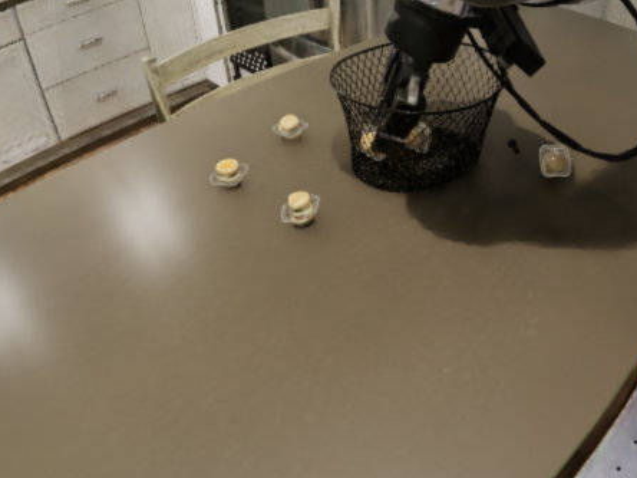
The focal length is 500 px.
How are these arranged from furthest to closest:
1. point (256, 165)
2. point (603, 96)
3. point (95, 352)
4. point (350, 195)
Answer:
point (603, 96), point (256, 165), point (350, 195), point (95, 352)

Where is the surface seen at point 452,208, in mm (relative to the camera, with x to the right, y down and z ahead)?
(136, -29, 493)

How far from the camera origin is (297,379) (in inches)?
14.38

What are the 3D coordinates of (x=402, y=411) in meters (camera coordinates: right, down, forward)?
(0.059, 0.122, 0.338)

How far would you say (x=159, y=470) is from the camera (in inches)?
12.36

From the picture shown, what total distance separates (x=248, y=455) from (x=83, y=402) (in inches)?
5.65

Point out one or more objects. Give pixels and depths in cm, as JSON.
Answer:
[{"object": "black wire mesh basket", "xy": [488, 114], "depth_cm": 47.3}]

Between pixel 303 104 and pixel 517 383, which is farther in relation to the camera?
pixel 303 104

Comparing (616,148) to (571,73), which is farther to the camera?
(571,73)

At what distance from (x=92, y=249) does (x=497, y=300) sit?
40.1cm

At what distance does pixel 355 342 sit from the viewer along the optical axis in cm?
38.6

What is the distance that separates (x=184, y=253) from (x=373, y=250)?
0.600 ft

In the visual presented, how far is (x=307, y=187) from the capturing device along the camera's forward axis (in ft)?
1.772

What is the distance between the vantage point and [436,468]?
302mm

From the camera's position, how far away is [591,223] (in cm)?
45.5

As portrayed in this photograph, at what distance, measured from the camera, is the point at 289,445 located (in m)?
0.325

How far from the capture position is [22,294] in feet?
1.469

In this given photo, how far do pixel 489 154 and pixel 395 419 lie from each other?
0.350m
